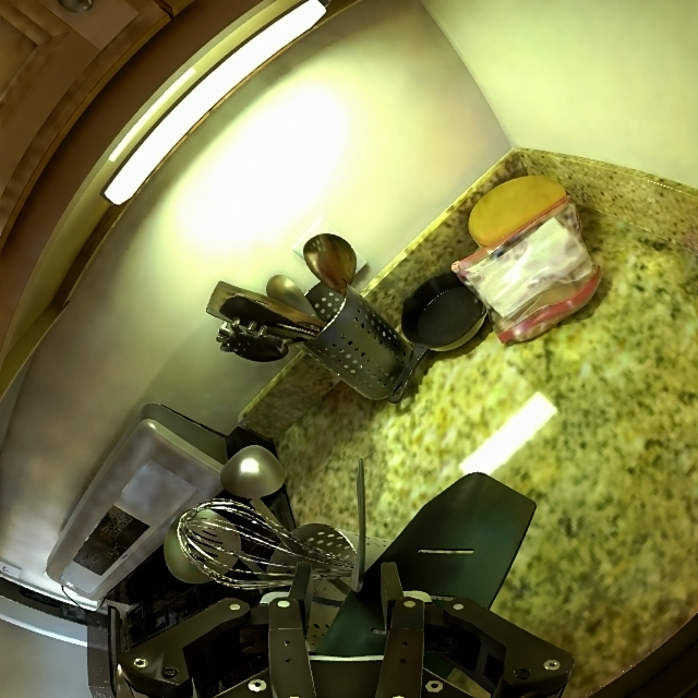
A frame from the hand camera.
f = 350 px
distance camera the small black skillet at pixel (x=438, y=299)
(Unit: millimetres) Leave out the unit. 606
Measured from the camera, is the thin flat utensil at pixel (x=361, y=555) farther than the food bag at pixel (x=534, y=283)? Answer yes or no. No.
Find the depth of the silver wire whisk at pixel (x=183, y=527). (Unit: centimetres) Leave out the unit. 26.2
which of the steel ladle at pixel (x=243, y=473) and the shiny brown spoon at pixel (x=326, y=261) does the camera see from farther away shiny brown spoon
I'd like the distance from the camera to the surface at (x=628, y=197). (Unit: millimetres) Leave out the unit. 367
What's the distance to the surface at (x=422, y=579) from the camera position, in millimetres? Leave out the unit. 189
